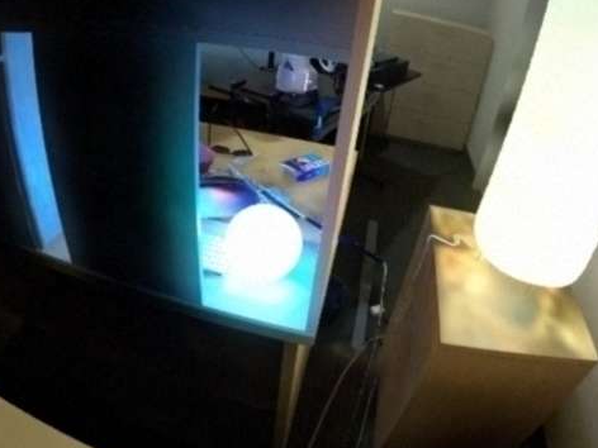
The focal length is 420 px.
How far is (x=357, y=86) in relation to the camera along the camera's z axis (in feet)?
1.493

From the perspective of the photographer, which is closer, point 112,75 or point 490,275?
point 112,75

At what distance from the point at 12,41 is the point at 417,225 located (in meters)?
2.199

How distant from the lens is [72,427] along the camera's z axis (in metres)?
1.163

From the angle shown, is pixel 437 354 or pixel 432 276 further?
pixel 432 276

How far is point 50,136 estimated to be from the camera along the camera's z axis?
0.595m

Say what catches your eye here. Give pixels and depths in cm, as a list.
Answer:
- glowing ball lamp [265, 255]: 70.9 cm
- plaster box [309, 168]: 114.1 cm

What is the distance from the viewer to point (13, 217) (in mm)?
736

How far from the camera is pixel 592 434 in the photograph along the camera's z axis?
0.908m

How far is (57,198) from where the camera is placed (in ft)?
2.191

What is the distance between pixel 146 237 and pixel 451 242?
774 millimetres

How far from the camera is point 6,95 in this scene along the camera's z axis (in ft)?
1.896

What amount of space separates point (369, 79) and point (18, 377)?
6.193ft

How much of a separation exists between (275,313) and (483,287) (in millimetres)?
517

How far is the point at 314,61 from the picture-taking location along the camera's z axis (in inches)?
75.33

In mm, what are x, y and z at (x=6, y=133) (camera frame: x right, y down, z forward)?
(-535, -153, 620)

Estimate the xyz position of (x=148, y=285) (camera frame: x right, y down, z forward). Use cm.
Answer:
(-27.7, 11.5, 73.2)
